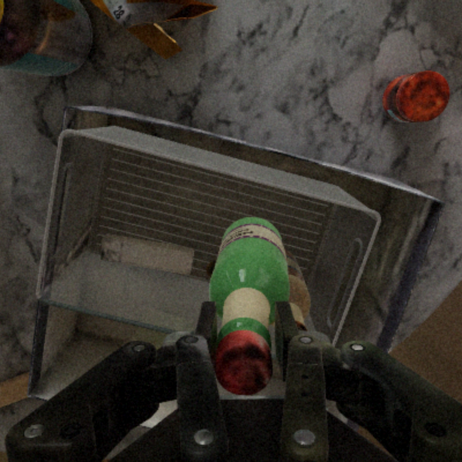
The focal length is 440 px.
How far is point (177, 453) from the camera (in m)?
0.114
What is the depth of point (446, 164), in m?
0.457
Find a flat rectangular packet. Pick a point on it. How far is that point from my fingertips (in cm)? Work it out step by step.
Where the fingertips would meet: pixel (245, 320), depth ≈ 21.3 cm
Flat rectangular packet: pixel (159, 259), depth ≈ 46.5 cm
Forward = object depth - fingertip depth = 46.5 - 21.3 = 25.2 cm
Right of the fingertips ≈ -8.5 cm
Down from the fingertips ≈ -1.3 cm
Straight-line distance = sqrt(forward^2 + right^2 + down^2) = sqrt(25.2^2 + (-8.5)^2 + (-1.3)^2) = 26.6 cm
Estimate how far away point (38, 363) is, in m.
0.411
